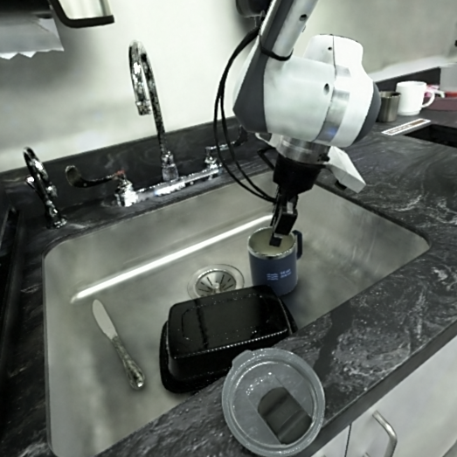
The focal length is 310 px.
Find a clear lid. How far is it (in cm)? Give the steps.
Pixel: (253, 397)
Opposite edges: (222, 403), (325, 403)
Span in the image = 325 - 222 = 103 px
Physical span ~ 8.7 cm
Depth = focal length * physical span / span in the image = 310 * 8.7 / 103 = 26.2 cm
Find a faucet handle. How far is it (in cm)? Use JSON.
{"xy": [77, 179], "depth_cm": 57.7}
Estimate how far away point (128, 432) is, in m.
0.403
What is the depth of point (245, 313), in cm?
49.1
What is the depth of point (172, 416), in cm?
28.1
